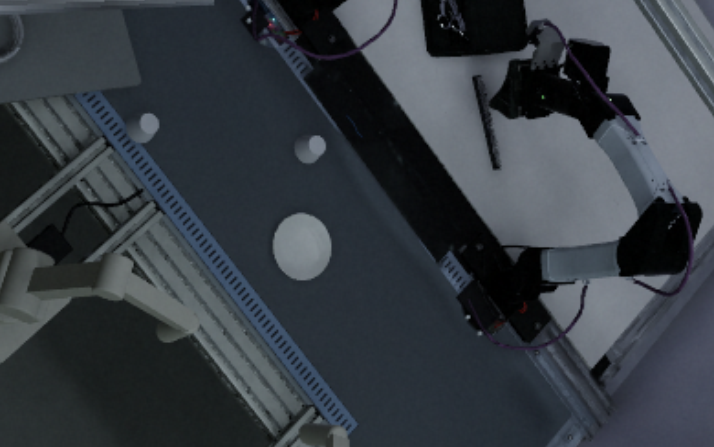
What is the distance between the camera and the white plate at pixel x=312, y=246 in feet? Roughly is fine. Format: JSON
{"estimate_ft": 9}

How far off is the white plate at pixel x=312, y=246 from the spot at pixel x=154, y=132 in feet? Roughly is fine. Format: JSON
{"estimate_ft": 1}

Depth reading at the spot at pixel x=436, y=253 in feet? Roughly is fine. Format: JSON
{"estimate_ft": 9}

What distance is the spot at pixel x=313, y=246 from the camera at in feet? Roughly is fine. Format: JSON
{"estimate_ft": 9}

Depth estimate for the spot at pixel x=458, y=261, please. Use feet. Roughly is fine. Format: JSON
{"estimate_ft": 9}

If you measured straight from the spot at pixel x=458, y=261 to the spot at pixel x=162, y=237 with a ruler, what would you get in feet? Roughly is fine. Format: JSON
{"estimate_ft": 2}

